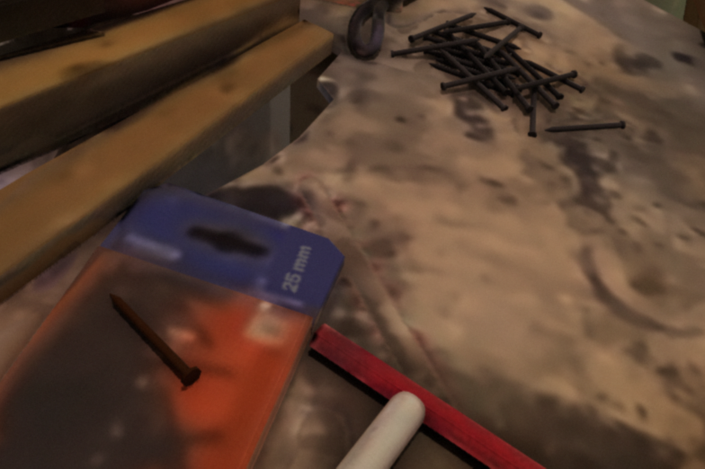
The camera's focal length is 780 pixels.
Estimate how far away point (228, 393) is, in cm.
19.2
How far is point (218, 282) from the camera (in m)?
0.223
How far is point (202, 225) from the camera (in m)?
0.238
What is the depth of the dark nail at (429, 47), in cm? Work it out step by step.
Actual size ~ 3.7 cm
Edge pixels: (391, 54), (480, 40)
Size in the image = sqrt((480 - 391)**2 + (54 - 40)**2) = 90 px
Depth = focal length * actual size / size in the image = 780 * 3.7 / 90 = 32.1 cm
